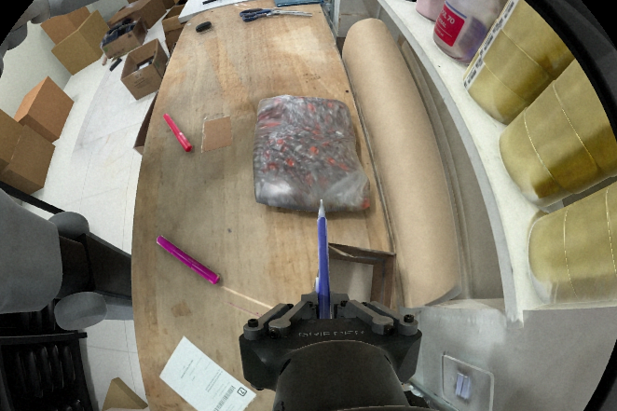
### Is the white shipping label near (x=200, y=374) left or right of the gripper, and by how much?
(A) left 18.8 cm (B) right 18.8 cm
A

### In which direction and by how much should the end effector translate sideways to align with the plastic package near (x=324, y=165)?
Right 1.0 cm.

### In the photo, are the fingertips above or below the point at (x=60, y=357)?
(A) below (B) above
B

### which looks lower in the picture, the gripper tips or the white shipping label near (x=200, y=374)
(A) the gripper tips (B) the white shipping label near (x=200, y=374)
B

